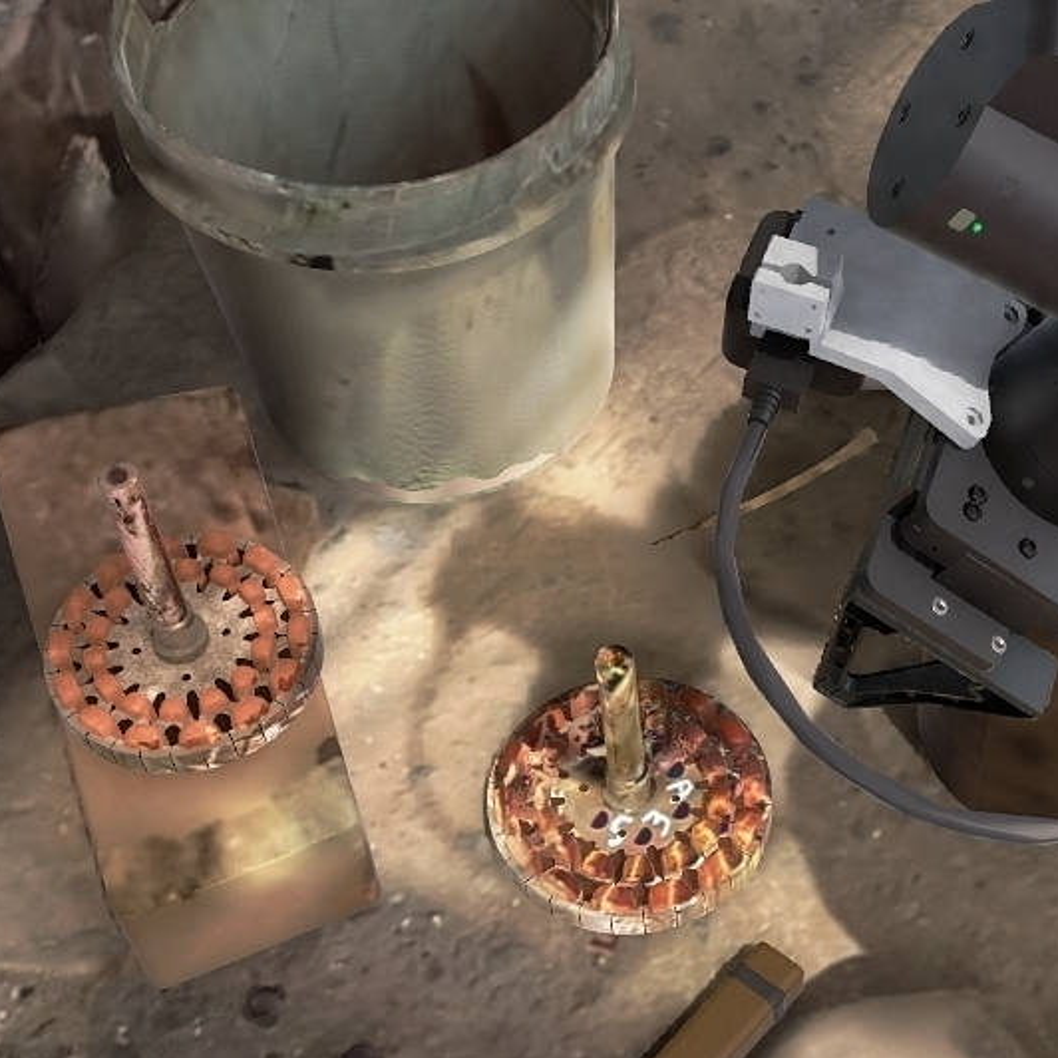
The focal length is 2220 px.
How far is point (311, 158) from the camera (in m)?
1.18
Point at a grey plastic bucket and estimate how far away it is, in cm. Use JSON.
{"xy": [468, 176], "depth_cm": 94.8}
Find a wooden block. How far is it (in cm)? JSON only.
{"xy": [174, 901], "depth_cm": 95.1}
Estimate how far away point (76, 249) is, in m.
1.22
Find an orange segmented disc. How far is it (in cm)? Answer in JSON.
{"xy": [193, 647], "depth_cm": 99.5}
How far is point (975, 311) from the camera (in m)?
0.61
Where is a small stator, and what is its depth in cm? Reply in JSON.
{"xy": [685, 812], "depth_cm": 103.0}
